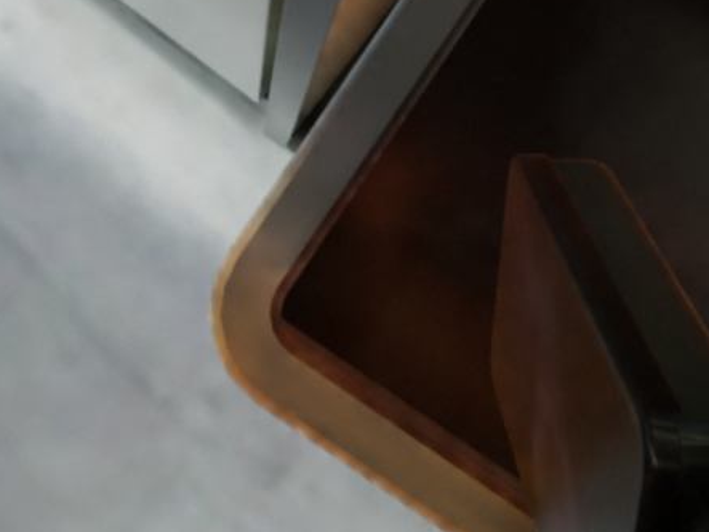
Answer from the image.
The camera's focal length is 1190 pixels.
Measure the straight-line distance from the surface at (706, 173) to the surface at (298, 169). Straight line: 6 in.
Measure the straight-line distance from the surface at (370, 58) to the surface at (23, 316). Straight line: 14 in.
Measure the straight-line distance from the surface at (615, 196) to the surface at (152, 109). Straight line: 14 in.
